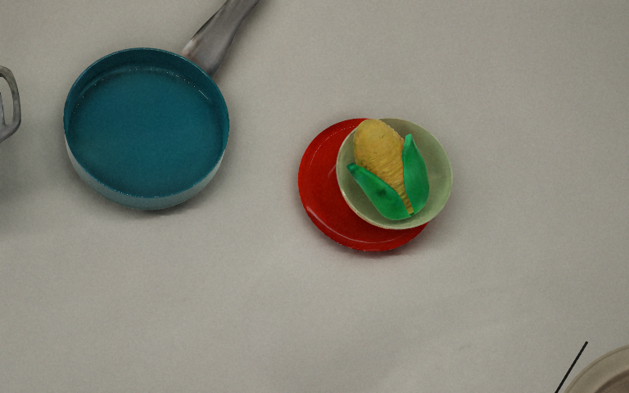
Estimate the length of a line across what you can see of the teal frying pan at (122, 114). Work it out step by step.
Actual size: about 10.6 cm
Opposite edges: (77, 77), (227, 111)
Size in the image = sqrt((227 - 77)^2 + (111 - 77)^2) = 154 px
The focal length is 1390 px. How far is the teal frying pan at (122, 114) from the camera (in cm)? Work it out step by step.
Distance from the camera = focal length * actual size / size in the image = 1390 * 10.6 / 154 = 95.7 cm
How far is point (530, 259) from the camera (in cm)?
98.7
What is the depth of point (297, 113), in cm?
100.2
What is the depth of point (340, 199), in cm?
98.0
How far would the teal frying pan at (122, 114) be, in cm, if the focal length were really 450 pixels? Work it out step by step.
Distance from the camera = focal length * actual size / size in the image = 450 * 10.6 / 154 = 31.0 cm
